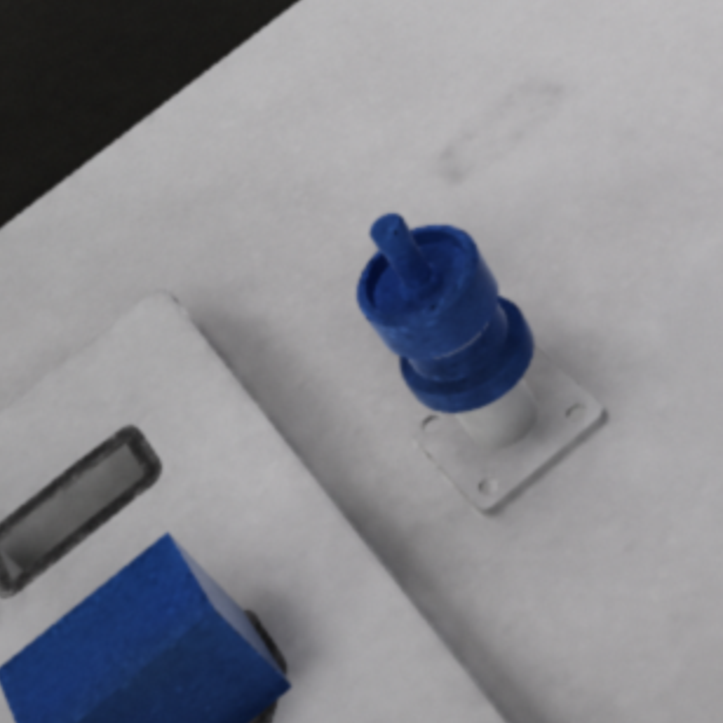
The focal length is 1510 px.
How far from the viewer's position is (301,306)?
7.76 inches

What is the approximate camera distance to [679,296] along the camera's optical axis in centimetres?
17.0

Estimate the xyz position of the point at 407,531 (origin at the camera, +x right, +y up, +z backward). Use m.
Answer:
(0.005, -0.019, -0.166)

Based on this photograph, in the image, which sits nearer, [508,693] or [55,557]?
[508,693]

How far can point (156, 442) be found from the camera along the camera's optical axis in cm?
17.9

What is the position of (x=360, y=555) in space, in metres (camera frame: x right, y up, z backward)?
(0.000, -0.020, -0.155)

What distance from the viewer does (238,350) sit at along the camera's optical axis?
197 millimetres

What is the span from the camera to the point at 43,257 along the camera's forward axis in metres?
0.230

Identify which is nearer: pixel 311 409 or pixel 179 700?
pixel 179 700

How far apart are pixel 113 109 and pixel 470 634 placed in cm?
14.0

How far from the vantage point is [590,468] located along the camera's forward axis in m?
0.160

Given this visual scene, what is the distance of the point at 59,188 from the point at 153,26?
4.8 cm

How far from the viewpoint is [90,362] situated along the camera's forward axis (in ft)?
0.638

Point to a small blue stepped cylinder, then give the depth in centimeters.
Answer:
(404,287), 15.1 centimeters

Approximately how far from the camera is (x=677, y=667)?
0.142m

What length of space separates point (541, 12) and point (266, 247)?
52 mm

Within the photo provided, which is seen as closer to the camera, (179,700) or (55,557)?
(179,700)

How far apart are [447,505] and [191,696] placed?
0.124ft
